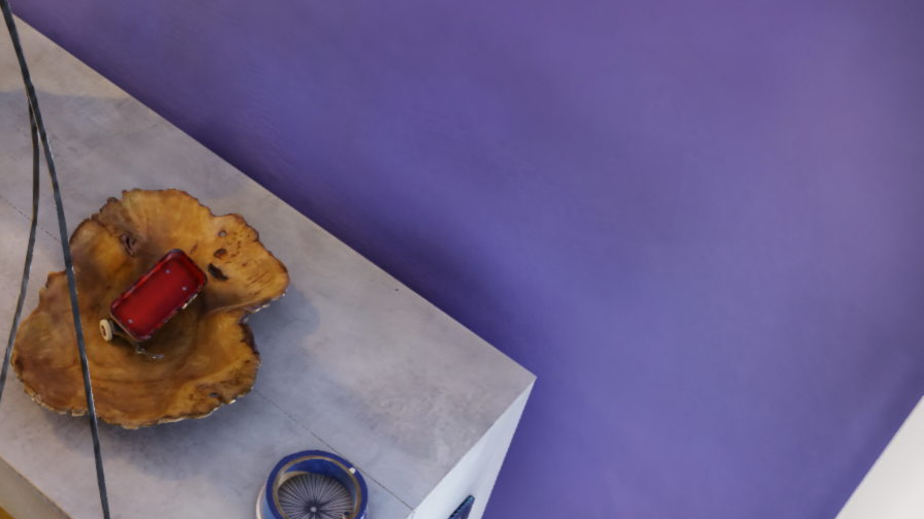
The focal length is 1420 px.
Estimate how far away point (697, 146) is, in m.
1.27
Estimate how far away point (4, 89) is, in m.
1.67
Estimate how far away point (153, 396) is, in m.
1.35
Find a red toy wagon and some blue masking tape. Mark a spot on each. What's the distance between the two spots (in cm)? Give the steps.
Red toy wagon: pixel (173, 291), depth ≈ 143.1 cm
Blue masking tape: pixel (319, 462), depth ≈ 133.2 cm
Difference in the image plane ≈ 21.3 cm
Depth difference = 143.1 - 133.2 = 9.9 cm
Total distance = sqrt(difference in the image plane^2 + depth difference^2) = sqrt(21.3^2 + 9.9^2) = 23.5 cm
